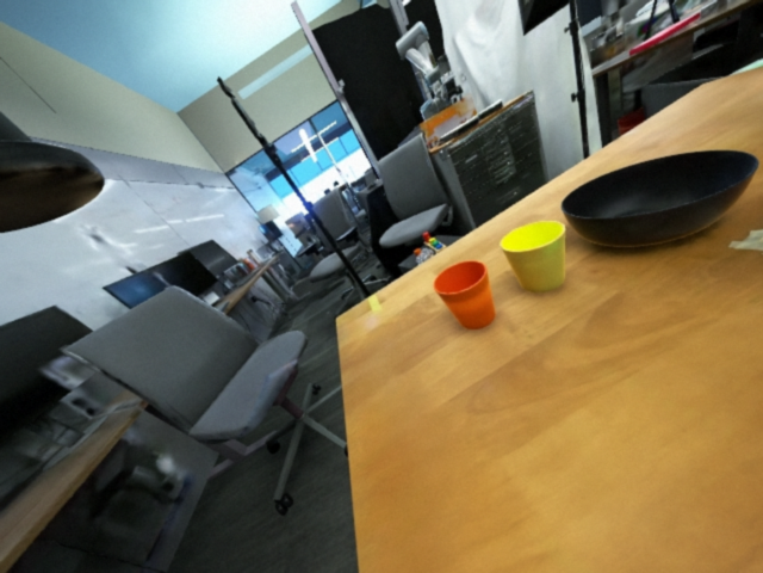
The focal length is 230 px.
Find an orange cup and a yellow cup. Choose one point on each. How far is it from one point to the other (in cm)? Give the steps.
Orange cup: pixel (463, 297), depth ≈ 30.0 cm
Yellow cup: pixel (539, 272), depth ≈ 30.9 cm
Offset across the image ≈ 11.3 cm
Depth offset = 30.9 - 30.0 = 0.9 cm
Distance = √(offset across the image² + depth offset²) = √(11.3² + 0.9²) = 11.3 cm
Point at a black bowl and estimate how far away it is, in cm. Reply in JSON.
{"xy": [665, 186], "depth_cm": 34.0}
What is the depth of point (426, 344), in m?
0.369
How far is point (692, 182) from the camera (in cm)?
31.6
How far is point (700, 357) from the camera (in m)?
0.194
